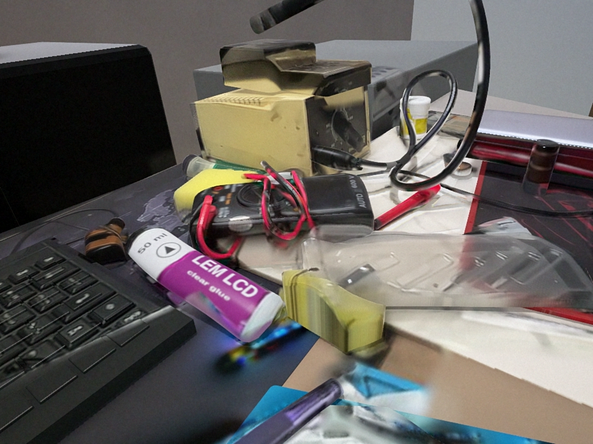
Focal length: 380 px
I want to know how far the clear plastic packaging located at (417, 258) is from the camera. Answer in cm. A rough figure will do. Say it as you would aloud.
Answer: Twenty-three centimetres
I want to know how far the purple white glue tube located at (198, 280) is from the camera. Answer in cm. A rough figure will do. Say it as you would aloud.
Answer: Twenty-one centimetres
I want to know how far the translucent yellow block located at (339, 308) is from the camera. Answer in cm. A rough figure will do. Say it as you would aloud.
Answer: Eighteen centimetres
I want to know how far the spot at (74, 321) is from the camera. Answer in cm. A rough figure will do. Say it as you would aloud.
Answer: Twenty centimetres
